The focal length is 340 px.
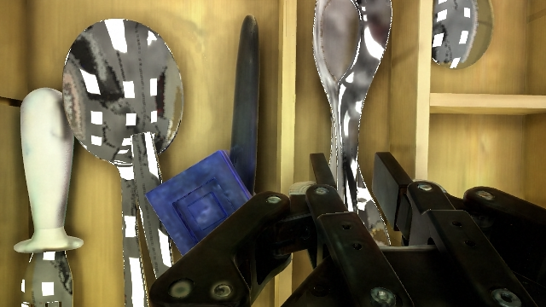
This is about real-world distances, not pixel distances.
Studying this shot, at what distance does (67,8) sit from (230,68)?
9.5 cm

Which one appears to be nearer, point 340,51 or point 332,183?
point 332,183

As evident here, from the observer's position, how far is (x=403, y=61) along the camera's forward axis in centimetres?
17.9

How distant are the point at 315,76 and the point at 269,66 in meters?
0.027

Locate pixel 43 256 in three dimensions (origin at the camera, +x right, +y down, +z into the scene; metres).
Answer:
(-0.122, 0.055, 0.180)

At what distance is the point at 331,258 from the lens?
0.093 meters

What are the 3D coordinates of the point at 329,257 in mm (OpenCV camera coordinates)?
(16, 29, 94)

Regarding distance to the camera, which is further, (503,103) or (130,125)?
(130,125)

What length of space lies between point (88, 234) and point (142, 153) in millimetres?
60

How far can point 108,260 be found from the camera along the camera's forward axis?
192mm

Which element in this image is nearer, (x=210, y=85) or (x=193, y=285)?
(x=193, y=285)

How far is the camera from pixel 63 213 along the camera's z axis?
18.2 centimetres

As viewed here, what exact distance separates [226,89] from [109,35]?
6.5cm

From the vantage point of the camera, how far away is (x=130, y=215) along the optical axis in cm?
17.7

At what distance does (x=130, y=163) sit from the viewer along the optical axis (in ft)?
0.590

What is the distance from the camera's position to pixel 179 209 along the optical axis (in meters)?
0.150

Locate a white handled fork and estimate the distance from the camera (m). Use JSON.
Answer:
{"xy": [37, 128], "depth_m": 0.173}

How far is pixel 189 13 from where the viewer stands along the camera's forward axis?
19.0 centimetres

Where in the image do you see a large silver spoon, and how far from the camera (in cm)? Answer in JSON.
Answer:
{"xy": [97, 91], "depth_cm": 18.2}
